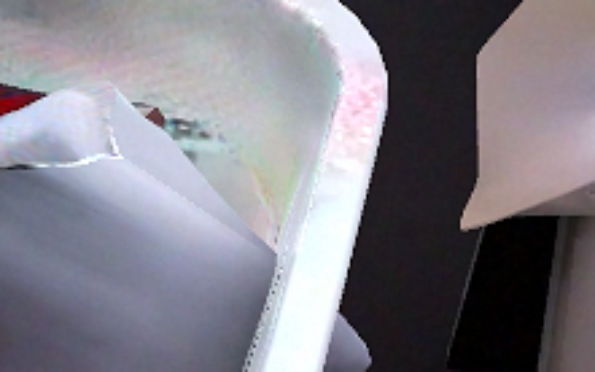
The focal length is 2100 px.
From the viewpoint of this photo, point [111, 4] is 109.7 cm away.
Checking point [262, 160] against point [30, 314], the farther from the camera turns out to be point [262, 160].
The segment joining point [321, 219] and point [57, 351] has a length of 13.5 cm.
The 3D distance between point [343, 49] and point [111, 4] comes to 12.9 cm.
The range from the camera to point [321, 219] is 96.6 cm.
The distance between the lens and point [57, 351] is 95.4 cm.
